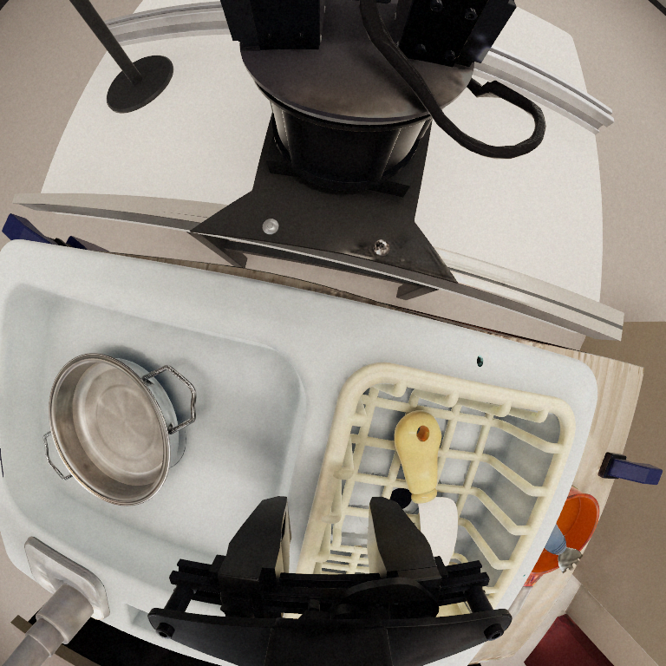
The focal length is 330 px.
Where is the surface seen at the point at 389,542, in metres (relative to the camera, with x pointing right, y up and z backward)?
(0.018, -0.068, -0.092)

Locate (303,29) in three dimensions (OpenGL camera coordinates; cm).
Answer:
(-1.1, 11.2, -8.6)

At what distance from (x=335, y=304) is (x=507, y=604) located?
8.99 inches

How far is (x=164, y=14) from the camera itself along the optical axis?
0.611ft

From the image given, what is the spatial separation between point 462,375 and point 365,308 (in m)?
0.055

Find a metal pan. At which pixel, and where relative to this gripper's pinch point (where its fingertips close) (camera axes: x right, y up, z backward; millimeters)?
[133,451], offset (-138, -4, -70)

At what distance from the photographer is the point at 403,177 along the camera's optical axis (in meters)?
0.179

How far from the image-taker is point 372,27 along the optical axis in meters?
0.079

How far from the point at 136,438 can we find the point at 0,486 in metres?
0.128

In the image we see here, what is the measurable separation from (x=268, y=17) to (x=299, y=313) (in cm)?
12.2

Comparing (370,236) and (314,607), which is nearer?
(314,607)

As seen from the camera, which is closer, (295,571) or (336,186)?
(295,571)

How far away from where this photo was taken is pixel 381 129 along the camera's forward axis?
0.112 metres

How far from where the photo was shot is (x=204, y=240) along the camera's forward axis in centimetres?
63.7

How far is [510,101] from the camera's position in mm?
108

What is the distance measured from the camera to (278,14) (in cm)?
7.8

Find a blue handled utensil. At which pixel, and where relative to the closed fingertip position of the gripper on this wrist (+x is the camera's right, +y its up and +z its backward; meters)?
(566, 559), offset (0.219, -0.133, -0.081)

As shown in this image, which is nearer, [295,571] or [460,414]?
[295,571]

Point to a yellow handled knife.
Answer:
(423,492)

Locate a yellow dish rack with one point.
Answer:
[326, 511]

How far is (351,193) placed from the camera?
0.196 meters
